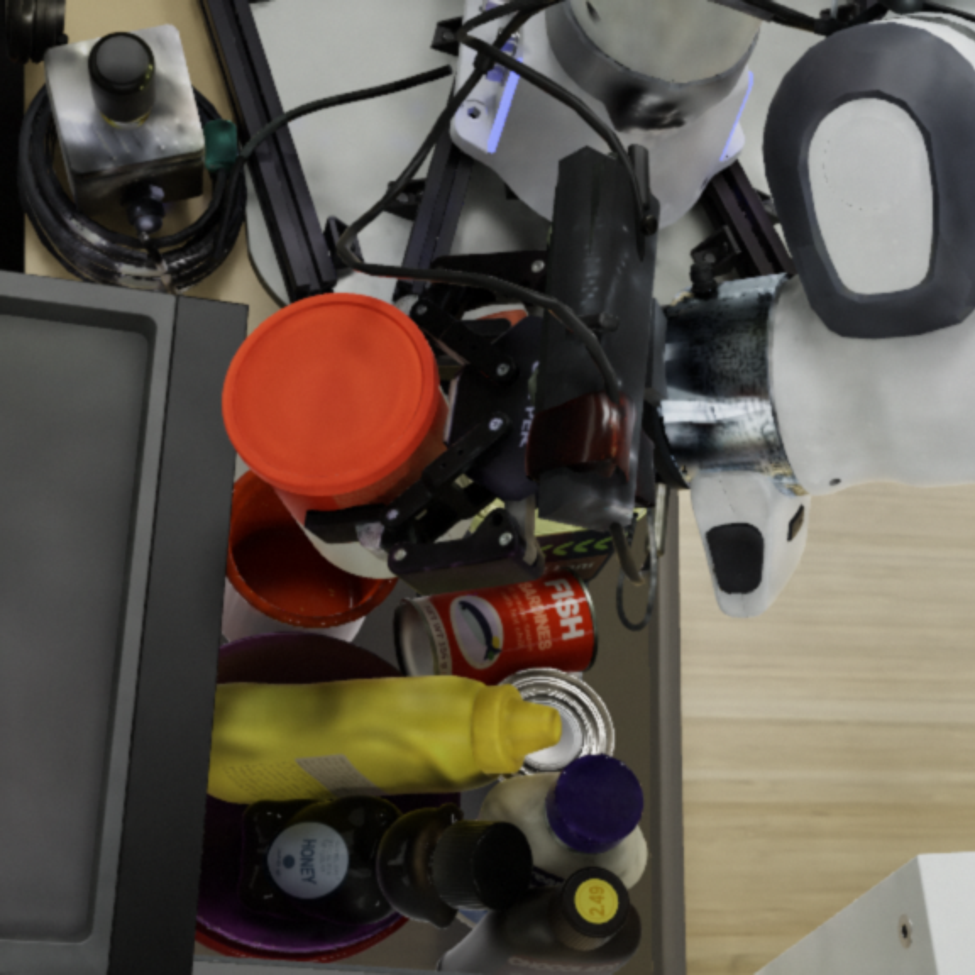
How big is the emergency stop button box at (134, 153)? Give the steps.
Actual size ≈ 11.8 cm
Endpoints: (106, 35), (153, 233)
Apparent size = √((153 − 106)² + (233 − 35)²) = 204 px
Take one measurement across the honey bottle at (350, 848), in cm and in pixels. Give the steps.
Actual size ≈ 5.9 cm
Endpoints: (346, 924), (353, 793)
Apparent size = √((353 − 346)² + (924 − 793)²) = 131 px
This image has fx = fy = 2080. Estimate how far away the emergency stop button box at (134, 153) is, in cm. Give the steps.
Distance from the camera = focal length × actual size ÷ apparent size = 2080 × 11.8 ÷ 204 = 120.3 cm
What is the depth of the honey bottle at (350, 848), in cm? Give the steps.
Distance from the camera = focal length × actual size ÷ apparent size = 2080 × 5.9 ÷ 131 = 93.7 cm
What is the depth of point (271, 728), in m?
0.943
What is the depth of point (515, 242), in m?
1.289
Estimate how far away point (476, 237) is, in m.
1.283
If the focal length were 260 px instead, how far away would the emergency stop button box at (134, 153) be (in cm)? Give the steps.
Distance from the camera = focal length × actual size ÷ apparent size = 260 × 11.8 ÷ 204 = 15.0 cm
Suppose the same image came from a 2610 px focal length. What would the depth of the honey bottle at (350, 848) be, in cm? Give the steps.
Distance from the camera = focal length × actual size ÷ apparent size = 2610 × 5.9 ÷ 131 = 117.5 cm
